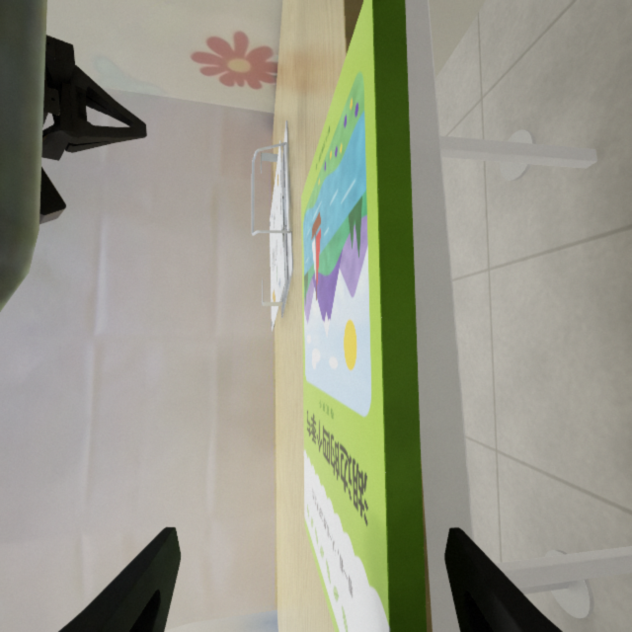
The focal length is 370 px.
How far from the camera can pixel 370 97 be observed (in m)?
0.101

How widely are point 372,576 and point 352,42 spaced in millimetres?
161

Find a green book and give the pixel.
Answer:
[376,283]

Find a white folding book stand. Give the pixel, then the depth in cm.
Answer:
(282, 253), 43.5 cm

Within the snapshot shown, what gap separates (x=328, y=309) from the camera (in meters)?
0.158

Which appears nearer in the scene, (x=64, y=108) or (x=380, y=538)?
(x=380, y=538)

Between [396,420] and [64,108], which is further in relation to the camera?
[64,108]

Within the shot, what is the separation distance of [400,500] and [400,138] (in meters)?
0.093

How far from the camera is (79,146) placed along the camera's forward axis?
0.360 meters

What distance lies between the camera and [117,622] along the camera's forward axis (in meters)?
0.080

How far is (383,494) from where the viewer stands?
3.59 inches

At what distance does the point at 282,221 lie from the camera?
1.438ft

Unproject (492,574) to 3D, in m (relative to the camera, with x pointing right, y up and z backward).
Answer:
(0.043, -0.063, -0.090)

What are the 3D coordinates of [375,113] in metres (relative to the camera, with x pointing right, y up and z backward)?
(0.016, 0.054, -0.097)

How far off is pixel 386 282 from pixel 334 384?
6.4cm

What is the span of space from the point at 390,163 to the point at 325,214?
0.070 m

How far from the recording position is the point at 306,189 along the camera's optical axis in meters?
0.222

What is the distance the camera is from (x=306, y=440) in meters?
0.223

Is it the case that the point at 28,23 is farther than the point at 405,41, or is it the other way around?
the point at 405,41
